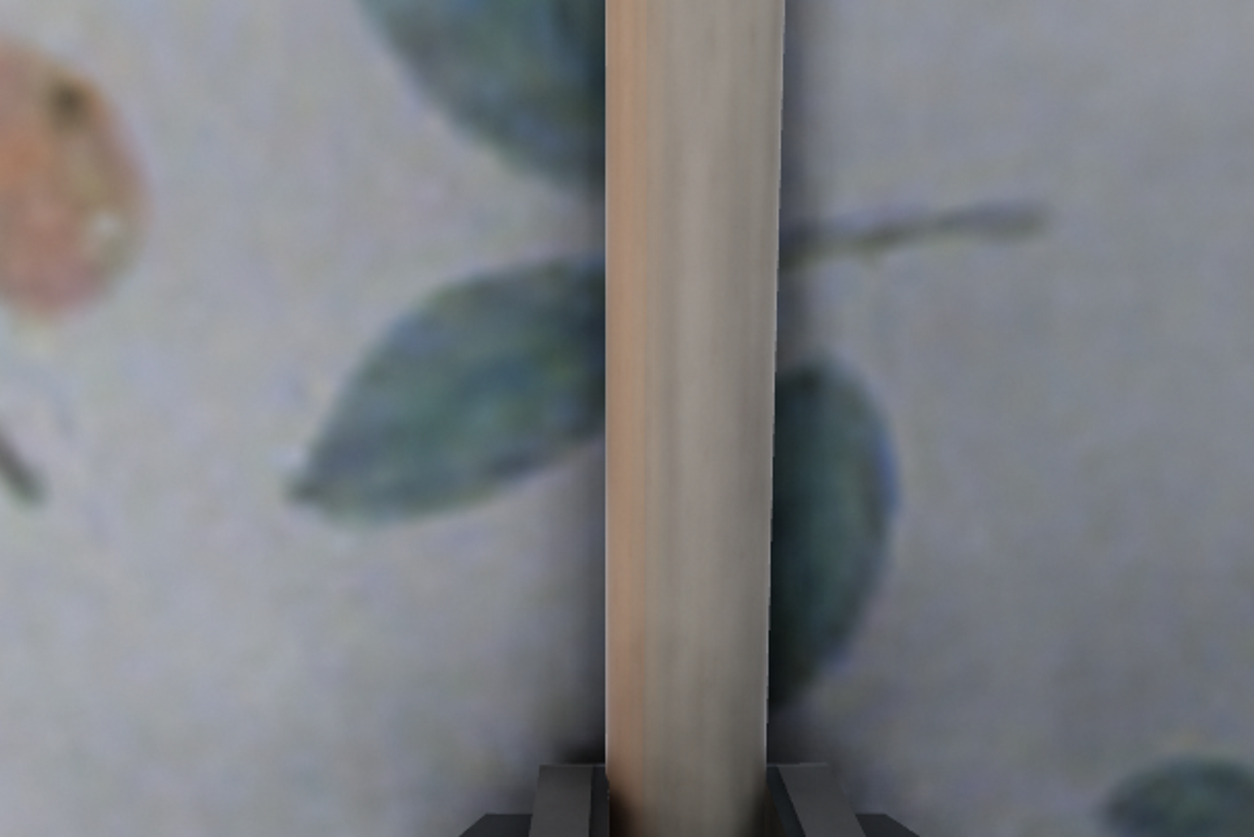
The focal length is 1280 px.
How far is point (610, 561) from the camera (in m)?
0.114
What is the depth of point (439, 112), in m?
0.116
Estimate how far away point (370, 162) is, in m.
0.117
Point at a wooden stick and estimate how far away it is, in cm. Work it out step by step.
Position in the image: (684, 563)
Endpoints: (605, 535), (770, 535)
Span in the image = 770 - 605 = 165 px
Physical span ≈ 1.4 cm
Distance = focal length * physical span / span in the image = 1280 * 1.4 / 165 = 10.9 cm
